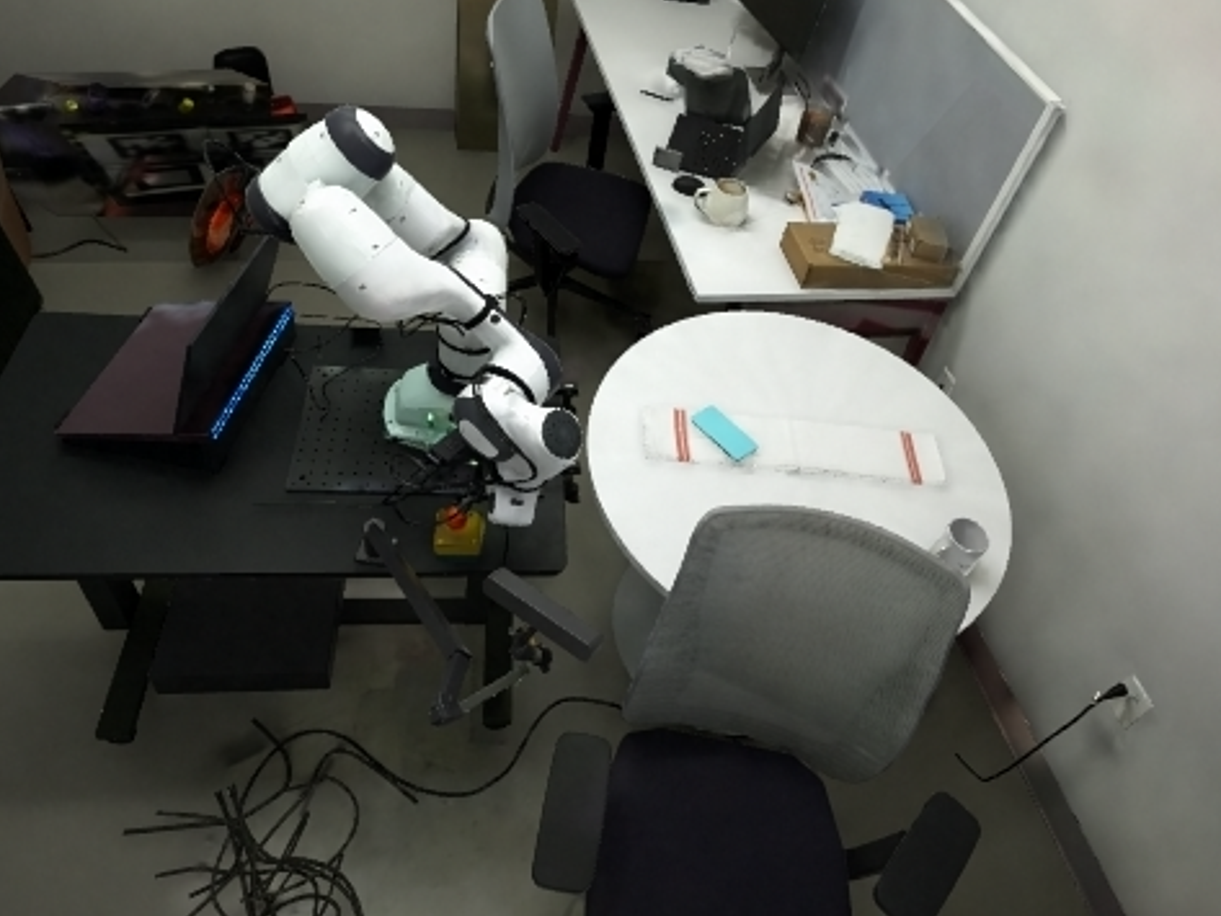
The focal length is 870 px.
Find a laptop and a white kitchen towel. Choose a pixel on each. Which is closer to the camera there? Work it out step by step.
Laptop: at (176, 344), depth ≈ 162.2 cm
White kitchen towel: at (899, 460), depth ≈ 188.7 cm
Comparison: 162.2 < 188.7
Closer: laptop
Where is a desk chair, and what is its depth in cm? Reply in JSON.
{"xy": [548, 225], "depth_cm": 235.7}
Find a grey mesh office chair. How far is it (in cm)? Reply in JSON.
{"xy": [814, 605], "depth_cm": 140.8}
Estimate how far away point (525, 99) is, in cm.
251.9
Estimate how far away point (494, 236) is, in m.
1.474
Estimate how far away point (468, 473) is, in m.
1.634
